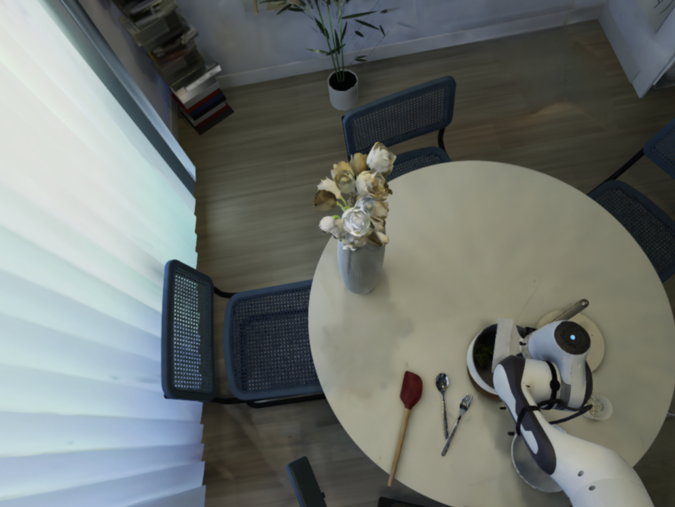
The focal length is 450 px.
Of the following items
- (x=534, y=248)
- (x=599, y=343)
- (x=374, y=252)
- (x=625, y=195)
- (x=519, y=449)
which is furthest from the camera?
(x=625, y=195)

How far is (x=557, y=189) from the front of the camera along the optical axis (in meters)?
1.565

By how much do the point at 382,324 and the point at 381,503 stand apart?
35.05 inches

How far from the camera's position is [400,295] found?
1467mm

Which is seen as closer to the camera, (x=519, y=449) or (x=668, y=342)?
(x=519, y=449)

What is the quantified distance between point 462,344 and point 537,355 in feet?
1.392

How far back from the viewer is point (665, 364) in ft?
4.371

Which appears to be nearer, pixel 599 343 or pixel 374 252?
pixel 374 252

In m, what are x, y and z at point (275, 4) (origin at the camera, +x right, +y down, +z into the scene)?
(-0.306, -1.225, 2.199)

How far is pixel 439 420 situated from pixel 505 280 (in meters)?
0.495

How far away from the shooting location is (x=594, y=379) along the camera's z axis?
4.368 ft

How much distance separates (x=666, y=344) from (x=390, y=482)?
0.928 meters

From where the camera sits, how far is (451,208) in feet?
5.142

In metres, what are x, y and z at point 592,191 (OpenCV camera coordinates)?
(1.074, -0.259, 1.889)

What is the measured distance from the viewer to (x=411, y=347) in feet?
4.606

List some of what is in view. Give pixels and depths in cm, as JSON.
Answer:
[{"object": "red spatula", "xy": [413, 385], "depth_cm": 134.9}, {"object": "flowers", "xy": [367, 206], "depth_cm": 90.9}, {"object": "chair", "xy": [624, 189], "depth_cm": 188.1}, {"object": "silver spoon", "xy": [443, 386], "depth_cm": 135.3}]

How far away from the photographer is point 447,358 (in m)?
1.384

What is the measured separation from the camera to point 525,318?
1411 mm
